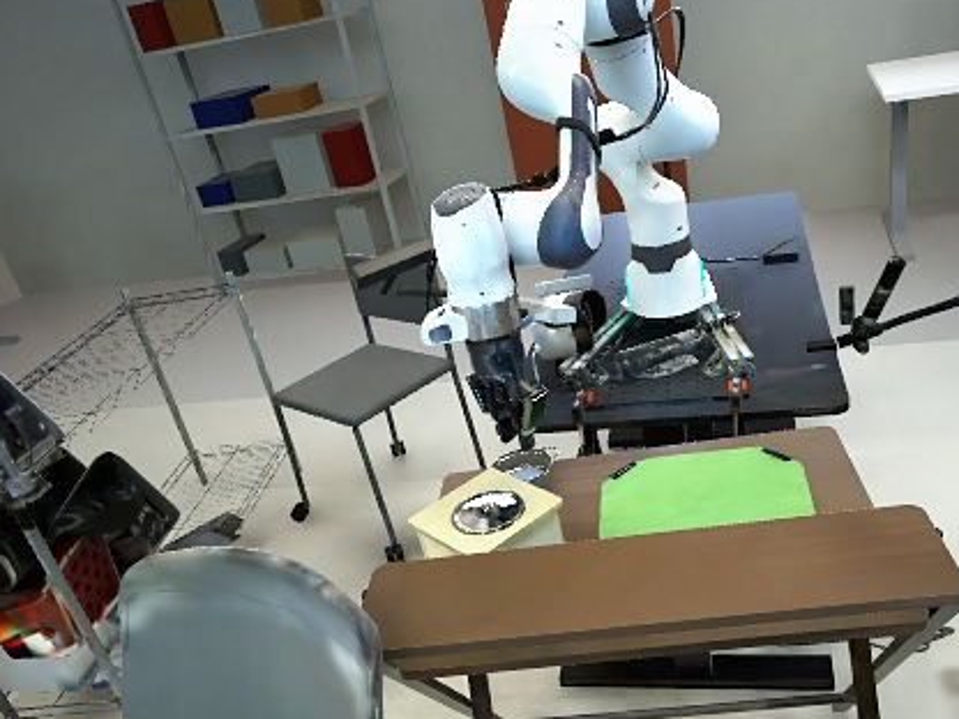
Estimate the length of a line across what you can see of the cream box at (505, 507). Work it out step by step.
Actual size ≈ 20.4 cm
Endpoints: (408, 519), (562, 501)
Size in the image = sqrt((562 - 408)^2 + (519 - 501)^2) = 155 px
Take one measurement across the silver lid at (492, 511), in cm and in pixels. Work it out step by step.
Actual size ≈ 9.6 cm
Endpoints: (454, 511), (525, 511)
Size in the image = 525 - 454 = 71 px
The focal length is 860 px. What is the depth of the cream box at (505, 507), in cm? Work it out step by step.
Distance = focal length * actual size / size in the image = 860 * 20.4 / 155 = 113.2 cm
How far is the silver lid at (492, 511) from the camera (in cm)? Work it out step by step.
Distance = focal length * actual size / size in the image = 860 * 9.6 / 71 = 116.3 cm
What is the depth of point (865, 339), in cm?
146.2
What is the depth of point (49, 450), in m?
1.850
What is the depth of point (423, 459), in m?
2.995
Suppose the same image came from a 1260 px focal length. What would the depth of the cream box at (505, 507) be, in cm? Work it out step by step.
Distance = focal length * actual size / size in the image = 1260 * 20.4 / 155 = 165.8 cm
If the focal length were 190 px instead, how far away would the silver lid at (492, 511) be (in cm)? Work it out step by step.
Distance = focal length * actual size / size in the image = 190 * 9.6 / 71 = 25.7 cm
